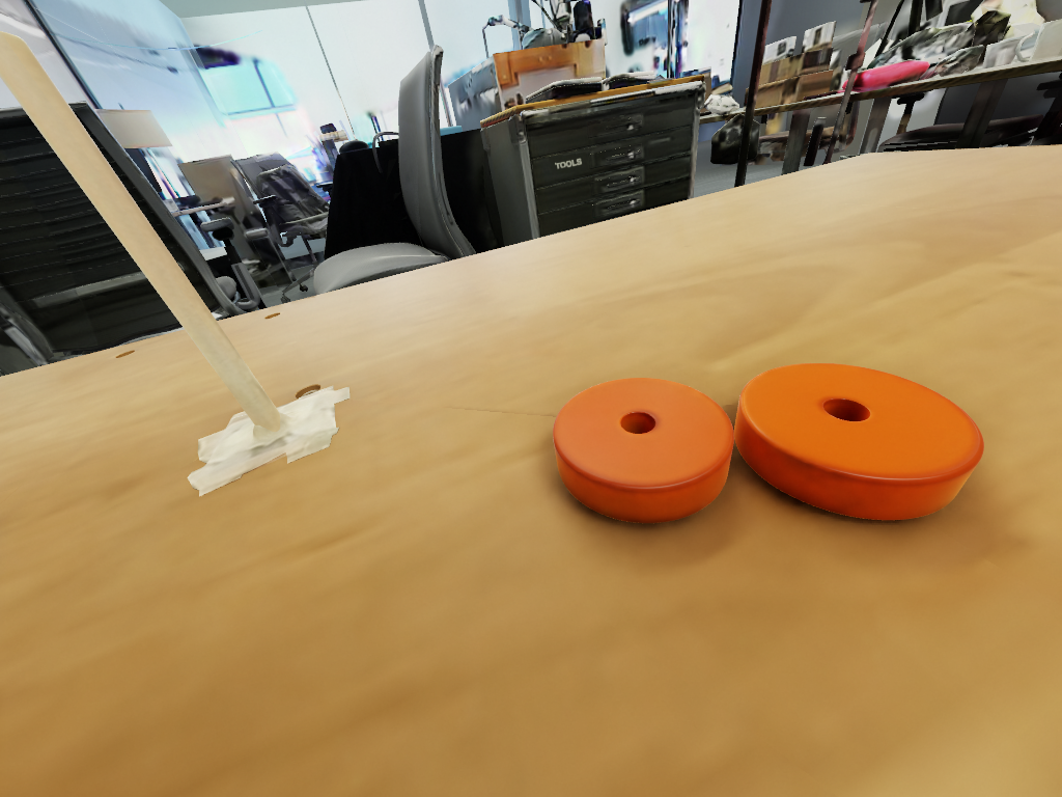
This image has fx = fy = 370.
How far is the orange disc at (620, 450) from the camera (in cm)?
6.9
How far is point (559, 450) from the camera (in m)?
0.076
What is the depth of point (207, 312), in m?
0.101
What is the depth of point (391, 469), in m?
0.096
